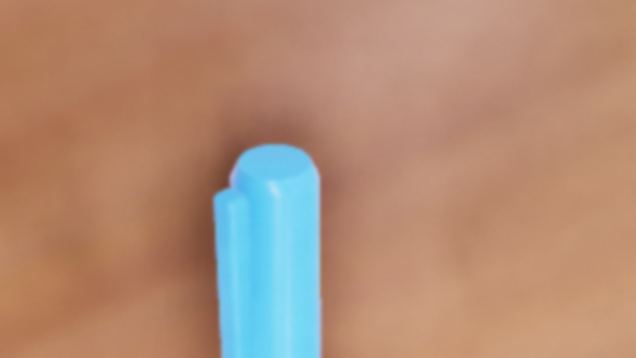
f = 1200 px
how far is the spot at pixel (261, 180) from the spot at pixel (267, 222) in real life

0.004 m

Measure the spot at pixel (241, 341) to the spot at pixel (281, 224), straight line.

0.015 m

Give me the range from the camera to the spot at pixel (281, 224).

0.120 m

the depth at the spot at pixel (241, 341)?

0.126 m

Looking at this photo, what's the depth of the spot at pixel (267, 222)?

0.119 m

